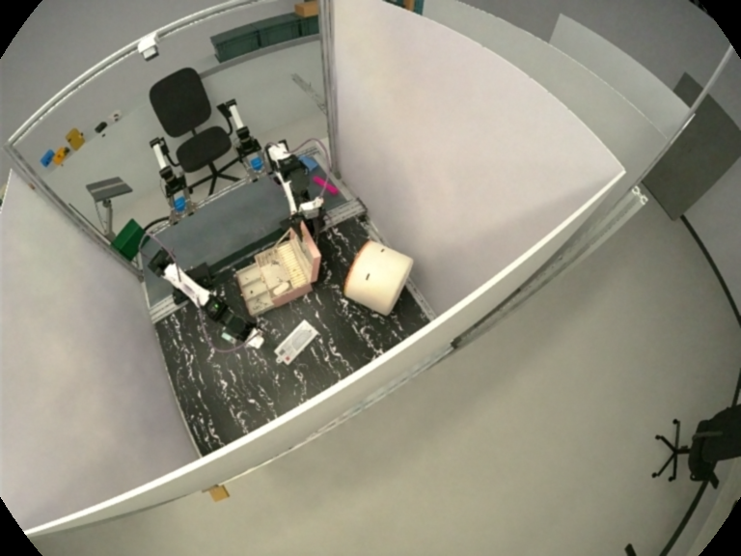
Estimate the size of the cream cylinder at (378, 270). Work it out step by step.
Physical size ≈ 22.6 cm
Edge pixels: (363, 304), (389, 248)
Apparent size = √((389 - 363)² + (304 - 248)²) = 62 px
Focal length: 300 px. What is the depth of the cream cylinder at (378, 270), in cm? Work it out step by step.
Distance from the camera = focal length × physical size / apparent size = 300 × 22.6 / 62 = 109.4 cm
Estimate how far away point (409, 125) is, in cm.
80.3
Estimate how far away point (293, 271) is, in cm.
118.3
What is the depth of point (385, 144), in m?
0.980
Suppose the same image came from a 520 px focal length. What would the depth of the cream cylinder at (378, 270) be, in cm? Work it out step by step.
Distance from the camera = focal length × physical size / apparent size = 520 × 22.6 / 62 = 189.5 cm
